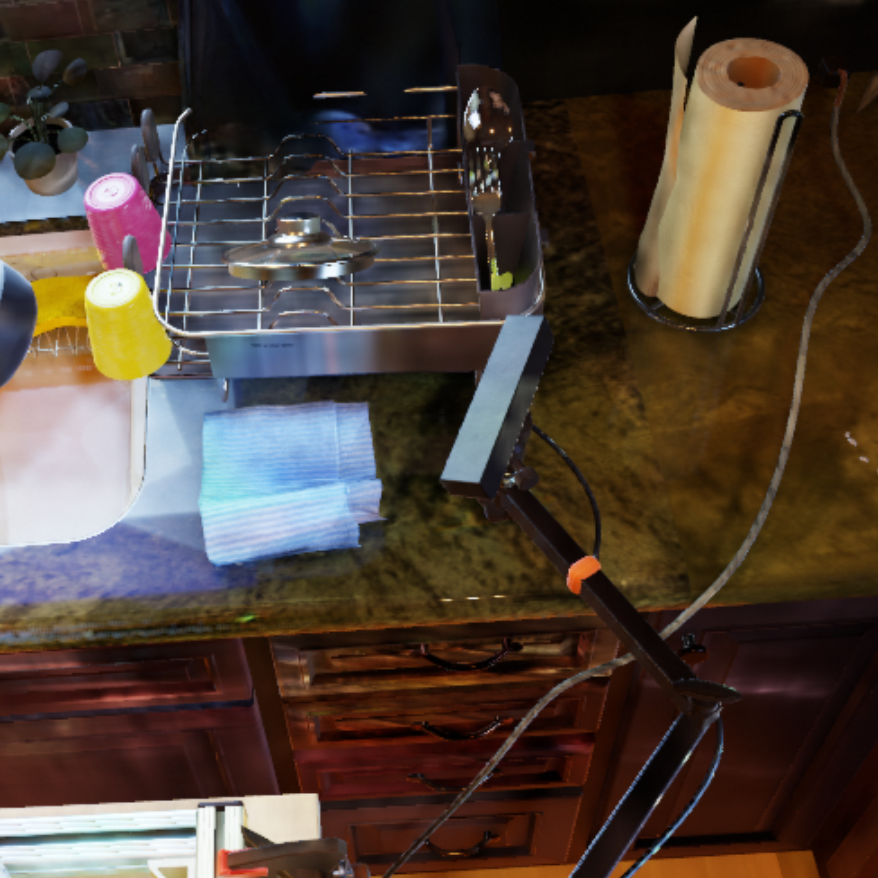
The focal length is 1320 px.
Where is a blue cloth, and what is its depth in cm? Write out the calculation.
Position in the image: (294, 452)
Opposite edges: (201, 490), (375, 466)
Apparent size = √((375 - 201)² + (490 - 466)²) = 176 px
Real size ≈ 16.2 cm
Depth = focal length · real size / apparent size = 1320 · 16.2 / 176 = 121.5 cm
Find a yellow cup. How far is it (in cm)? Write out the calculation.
Position in the image: (126, 328)
Opposite edges: (100, 273), (143, 377)
Apparent size = √((143 - 100)² + (377 - 273)²) = 113 px
Real size ≈ 10.5 cm
Depth = focal length · real size / apparent size = 1320 · 10.5 / 113 = 122.7 cm
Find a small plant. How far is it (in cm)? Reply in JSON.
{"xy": [49, 146], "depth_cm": 143.4}
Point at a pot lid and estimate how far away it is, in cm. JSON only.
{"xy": [304, 256], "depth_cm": 122.1}
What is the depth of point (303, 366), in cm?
122.2
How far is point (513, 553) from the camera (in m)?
1.154
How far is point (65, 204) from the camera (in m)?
1.486
